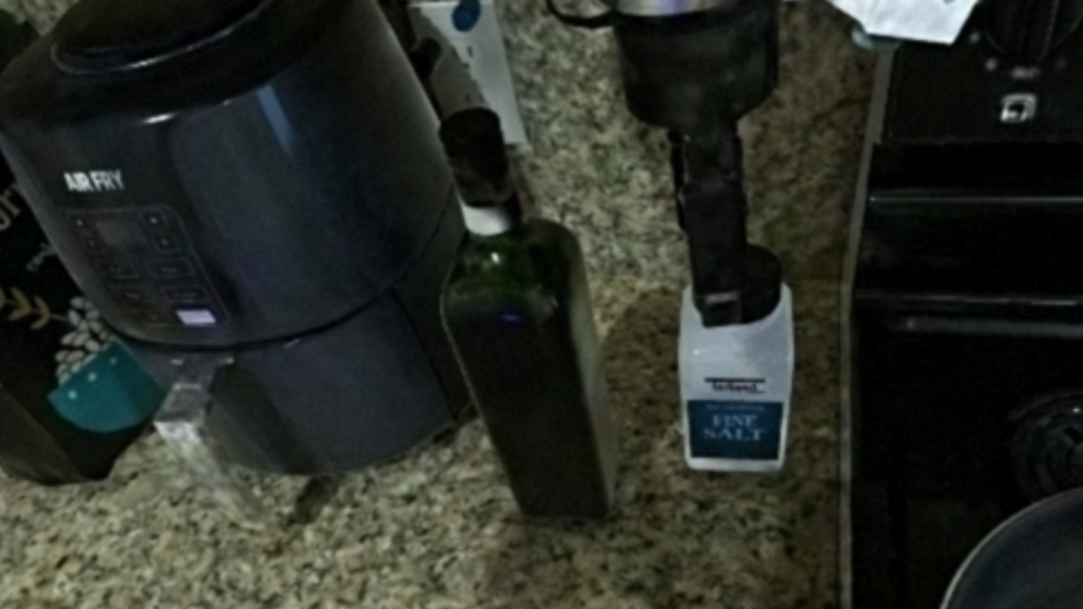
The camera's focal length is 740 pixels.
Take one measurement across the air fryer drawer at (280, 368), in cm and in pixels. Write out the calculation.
Actual size ≈ 17.5 cm
Endpoints: (159, 431), (402, 307)
Apparent size = √((402 - 159)² + (431 - 307)²) = 273 px
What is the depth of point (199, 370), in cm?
49.6
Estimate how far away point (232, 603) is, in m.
0.565
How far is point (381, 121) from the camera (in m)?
0.482
